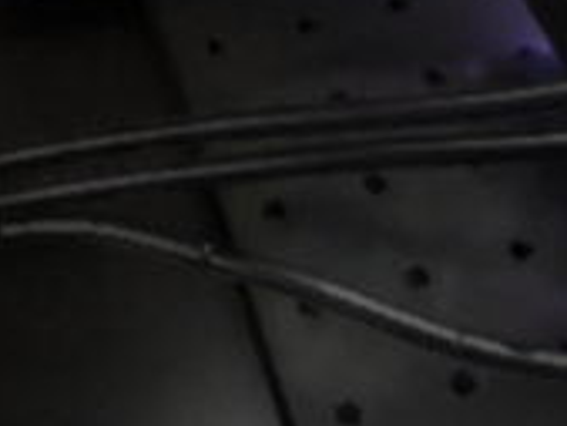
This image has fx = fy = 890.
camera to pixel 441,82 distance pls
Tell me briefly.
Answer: Approximately 23.7 cm.
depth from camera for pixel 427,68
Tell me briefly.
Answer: Estimated at 23.5 cm.
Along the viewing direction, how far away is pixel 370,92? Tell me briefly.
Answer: 23.0 cm from the camera.
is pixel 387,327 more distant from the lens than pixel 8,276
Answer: No.
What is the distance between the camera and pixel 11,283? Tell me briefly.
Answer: Roughly 21.2 cm from the viewpoint.
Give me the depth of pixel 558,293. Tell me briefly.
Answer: Roughly 20.7 cm.
